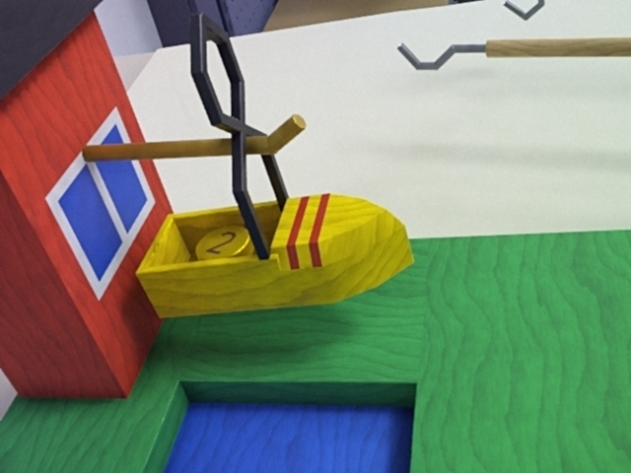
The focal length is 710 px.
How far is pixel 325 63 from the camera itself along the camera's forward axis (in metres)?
0.478

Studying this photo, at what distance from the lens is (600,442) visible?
0.630ft

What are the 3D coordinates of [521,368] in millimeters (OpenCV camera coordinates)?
(63, 40, 217)

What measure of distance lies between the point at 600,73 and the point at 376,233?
24.9cm

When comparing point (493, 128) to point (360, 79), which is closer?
point (493, 128)

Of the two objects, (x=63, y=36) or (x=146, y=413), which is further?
(x=146, y=413)

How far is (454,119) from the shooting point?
0.389 metres

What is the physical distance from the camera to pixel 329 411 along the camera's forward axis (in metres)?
0.233

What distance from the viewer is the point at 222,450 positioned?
22.9 centimetres

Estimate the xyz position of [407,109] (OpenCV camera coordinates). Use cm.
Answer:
(5.3, -7.3, 40.8)

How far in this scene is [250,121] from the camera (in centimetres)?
43.4

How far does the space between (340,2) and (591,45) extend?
1.009 metres

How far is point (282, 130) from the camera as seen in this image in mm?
201

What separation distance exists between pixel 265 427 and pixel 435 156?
7.28 inches

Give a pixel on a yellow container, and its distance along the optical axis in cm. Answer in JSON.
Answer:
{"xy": [347, 236], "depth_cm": 21.1}

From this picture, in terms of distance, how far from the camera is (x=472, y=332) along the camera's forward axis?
0.759 feet

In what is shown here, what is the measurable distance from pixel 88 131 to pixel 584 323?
167 mm

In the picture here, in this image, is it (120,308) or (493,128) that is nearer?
(120,308)

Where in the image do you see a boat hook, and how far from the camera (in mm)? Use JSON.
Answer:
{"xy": [606, 48], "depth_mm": 310}
